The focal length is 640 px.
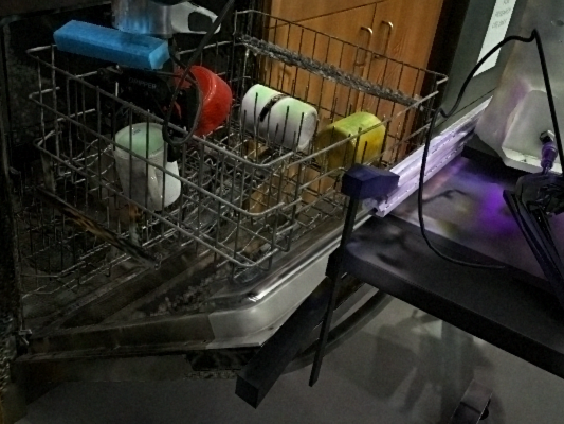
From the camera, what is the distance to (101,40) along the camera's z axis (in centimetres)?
72.7

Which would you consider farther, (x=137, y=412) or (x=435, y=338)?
(x=435, y=338)

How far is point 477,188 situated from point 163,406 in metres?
0.895

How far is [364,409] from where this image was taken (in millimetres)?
1415

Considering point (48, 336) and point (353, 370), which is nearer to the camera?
point (48, 336)

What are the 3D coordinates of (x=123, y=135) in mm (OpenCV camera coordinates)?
(-217, -105, 879)

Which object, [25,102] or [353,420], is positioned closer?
[353,420]

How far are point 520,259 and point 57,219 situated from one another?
111.2 cm

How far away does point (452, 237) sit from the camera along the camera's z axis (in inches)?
25.09

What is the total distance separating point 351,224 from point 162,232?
0.330 metres

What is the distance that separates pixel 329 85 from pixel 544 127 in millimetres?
964

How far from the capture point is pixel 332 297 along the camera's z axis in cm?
65.2

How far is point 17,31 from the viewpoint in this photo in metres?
1.493

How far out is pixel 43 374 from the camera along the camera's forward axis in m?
1.122

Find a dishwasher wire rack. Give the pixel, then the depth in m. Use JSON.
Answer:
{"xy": [203, 214], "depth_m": 0.957}

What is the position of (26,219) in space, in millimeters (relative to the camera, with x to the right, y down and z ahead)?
(-583, 18, 1477)

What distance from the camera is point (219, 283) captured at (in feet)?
3.214

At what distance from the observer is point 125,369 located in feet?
3.109
